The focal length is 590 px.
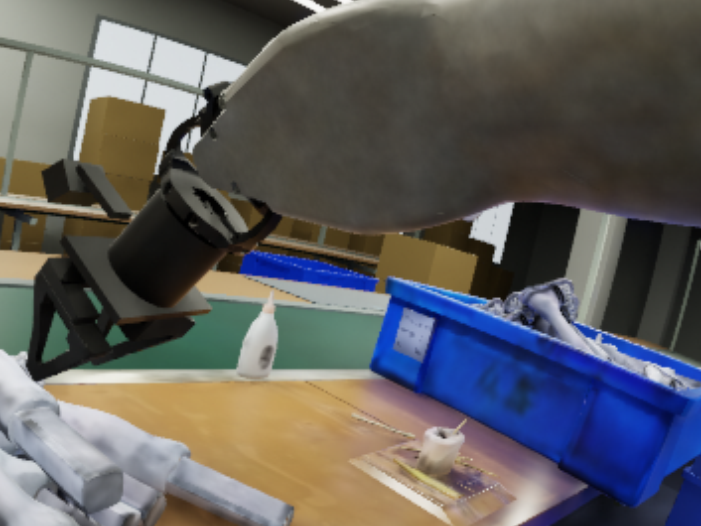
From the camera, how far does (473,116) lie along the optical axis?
180 mm

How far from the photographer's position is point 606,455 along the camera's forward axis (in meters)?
0.629

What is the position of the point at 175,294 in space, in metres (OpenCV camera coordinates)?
(-0.105, 0.018, 0.347)

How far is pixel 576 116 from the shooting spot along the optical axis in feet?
0.489

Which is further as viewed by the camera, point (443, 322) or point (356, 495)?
point (443, 322)

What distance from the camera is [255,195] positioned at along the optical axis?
28.8 centimetres

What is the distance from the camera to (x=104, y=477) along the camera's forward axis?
0.240m

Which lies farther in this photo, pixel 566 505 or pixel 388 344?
pixel 388 344

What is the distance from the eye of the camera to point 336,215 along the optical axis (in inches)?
9.82

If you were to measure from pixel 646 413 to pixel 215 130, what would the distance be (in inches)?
22.31

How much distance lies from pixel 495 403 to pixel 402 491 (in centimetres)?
31.4

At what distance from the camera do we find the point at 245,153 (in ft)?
0.911

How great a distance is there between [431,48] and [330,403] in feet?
1.829

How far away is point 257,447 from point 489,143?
15.41 inches

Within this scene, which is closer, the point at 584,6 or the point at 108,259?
the point at 584,6

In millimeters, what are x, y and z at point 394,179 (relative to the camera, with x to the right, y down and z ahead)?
(17, -31, 218)

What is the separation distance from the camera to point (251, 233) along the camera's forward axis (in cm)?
32.1

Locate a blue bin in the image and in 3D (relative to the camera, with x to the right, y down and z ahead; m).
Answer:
(604, 423), at (0.306, 0.171, 0.641)
